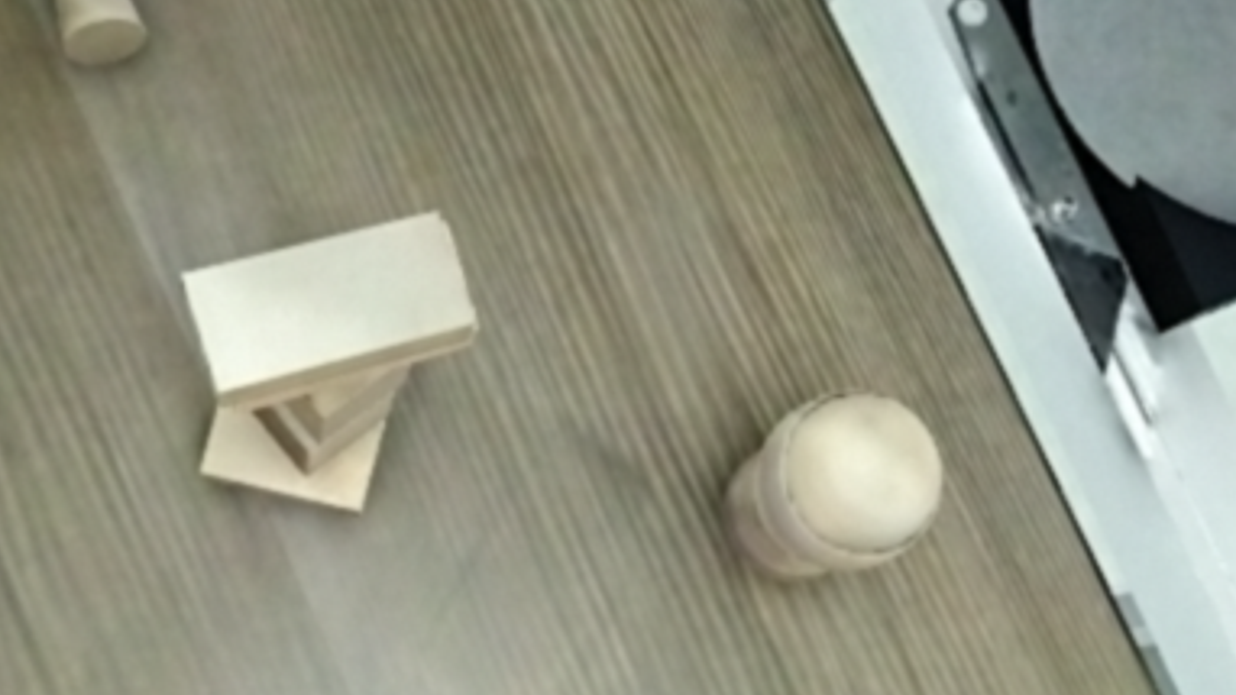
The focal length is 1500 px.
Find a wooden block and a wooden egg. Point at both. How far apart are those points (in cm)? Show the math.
Wooden block: pixel (406, 269), depth ≈ 34.6 cm
Wooden egg: pixel (846, 444), depth ≈ 38.5 cm
Difference across the image ≈ 11.4 cm
Depth difference = 38.5 − 34.6 = 3.9 cm
Total distance = √(difference across the image² + depth difference²) = √(11.4² + 3.9²) = 12.0 cm
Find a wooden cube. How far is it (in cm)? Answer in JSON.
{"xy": [312, 408], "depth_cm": 36.8}
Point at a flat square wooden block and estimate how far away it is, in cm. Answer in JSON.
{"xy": [228, 441], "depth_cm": 41.8}
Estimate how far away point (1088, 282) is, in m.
0.500
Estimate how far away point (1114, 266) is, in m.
0.504
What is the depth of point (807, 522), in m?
0.396
